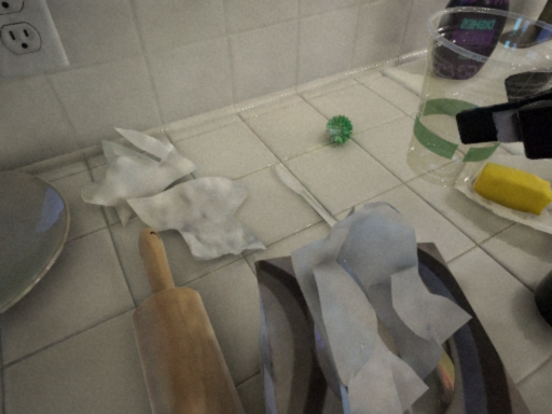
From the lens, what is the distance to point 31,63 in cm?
39.2

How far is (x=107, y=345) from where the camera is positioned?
1.042 feet

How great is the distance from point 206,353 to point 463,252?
28.1 cm

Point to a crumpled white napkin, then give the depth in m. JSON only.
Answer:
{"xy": [193, 218], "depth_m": 0.406}

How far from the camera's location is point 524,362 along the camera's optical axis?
0.308 m

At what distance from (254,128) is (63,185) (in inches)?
10.29

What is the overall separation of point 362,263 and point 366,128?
40.9 cm

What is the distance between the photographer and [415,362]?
0.567 feet

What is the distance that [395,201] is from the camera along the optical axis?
1.433ft

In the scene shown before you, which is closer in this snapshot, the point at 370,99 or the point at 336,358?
the point at 336,358

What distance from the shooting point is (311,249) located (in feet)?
0.519

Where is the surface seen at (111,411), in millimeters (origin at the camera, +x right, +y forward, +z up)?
(-126, 282, -156)

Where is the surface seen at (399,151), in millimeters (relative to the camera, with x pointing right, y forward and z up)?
(168, 501, 75)

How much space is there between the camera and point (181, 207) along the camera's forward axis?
1.347 feet

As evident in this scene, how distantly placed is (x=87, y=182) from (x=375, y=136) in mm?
388

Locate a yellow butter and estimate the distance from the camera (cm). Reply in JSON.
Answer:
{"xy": [538, 192], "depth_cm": 40.2}

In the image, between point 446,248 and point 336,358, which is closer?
point 336,358

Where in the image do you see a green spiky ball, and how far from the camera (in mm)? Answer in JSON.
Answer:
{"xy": [340, 125], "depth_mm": 492}

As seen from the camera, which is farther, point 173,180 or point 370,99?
point 370,99

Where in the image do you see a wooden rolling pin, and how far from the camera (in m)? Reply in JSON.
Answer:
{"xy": [167, 334], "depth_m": 0.265}

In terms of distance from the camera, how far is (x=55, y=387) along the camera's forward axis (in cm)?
29.4
